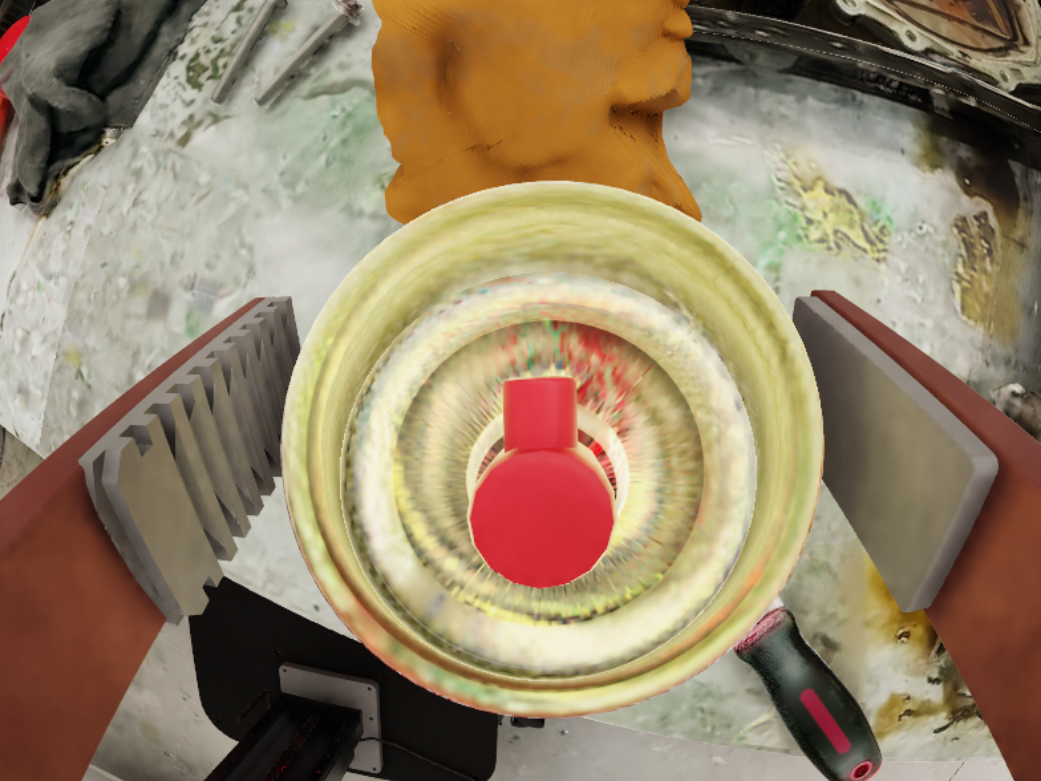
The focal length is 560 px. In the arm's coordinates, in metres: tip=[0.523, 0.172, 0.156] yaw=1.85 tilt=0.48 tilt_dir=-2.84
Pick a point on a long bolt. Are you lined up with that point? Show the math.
Long bolt: pixel (351, 8)
Going straight down, the gripper lands at: (551, 375)
Offset right in the image ≈ -0.088 m
Offset up in the image ≈ 0.165 m
Image right, in the arm's axes = (cos(yaw), sin(yaw)) = (cos(1.85), sin(1.85)) = (-0.276, 0.961)
Image up, in the arm's axes = (-sin(yaw), cos(yaw)) = (-0.961, -0.276)
Move = offset right * image right + offset up * image up = -0.088 * (-0.276, 0.961) + 0.165 * (-0.961, -0.276) = (-0.134, -0.130) m
New position = tip + move = (0.523, 0.172) + (-0.134, -0.130) = (0.389, 0.042) m
Length of the move = sqrt((-0.134)^2 + (-0.130)^2) = 0.187 m
Lined up (within 0.02 m)? 0.187 >= 0.02, so no
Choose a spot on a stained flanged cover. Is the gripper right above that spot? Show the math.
Stained flanged cover: pixel (942, 15)
Going straight down, the gripper lands at: (551, 375)
Offset right in the image ≈ 0.206 m
Offset up in the image ≈ 0.183 m
Image right, in the arm's axes = (cos(yaw), sin(yaw)) = (cos(1.85), sin(1.85)) = (-0.276, 0.961)
Image up, in the arm's axes = (-sin(yaw), cos(yaw)) = (-0.961, -0.276)
Move = offset right * image right + offset up * image up = 0.206 * (-0.276, 0.961) + 0.183 * (-0.961, -0.276) = (-0.233, 0.147) m
New position = tip + move = (0.523, 0.172) + (-0.233, 0.147) = (0.290, 0.319) m
Length of the move = sqrt((-0.233)^2 + 0.147^2) = 0.275 m
Lined up (within 0.02 m)? 0.275 >= 0.02, so no
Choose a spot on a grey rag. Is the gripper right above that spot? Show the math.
Grey rag: pixel (125, 9)
Going straight down, the gripper lands at: (551, 375)
Offset right in the image ≈ -0.233 m
Offset up in the image ≈ 0.202 m
Image right, in the arm's axes = (cos(yaw), sin(yaw)) = (cos(1.85), sin(1.85)) = (-0.276, 0.961)
Image up, in the arm's axes = (-sin(yaw), cos(yaw)) = (-0.961, -0.276)
Move = offset right * image right + offset up * image up = -0.233 * (-0.276, 0.961) + 0.202 * (-0.961, -0.276) = (-0.130, -0.280) m
New position = tip + move = (0.523, 0.172) + (-0.130, -0.280) = (0.393, -0.108) m
Length of the move = sqrt((-0.130)^2 + (-0.280)^2) = 0.309 m
Lined up (within 0.02 m)? 0.309 >= 0.02, so no
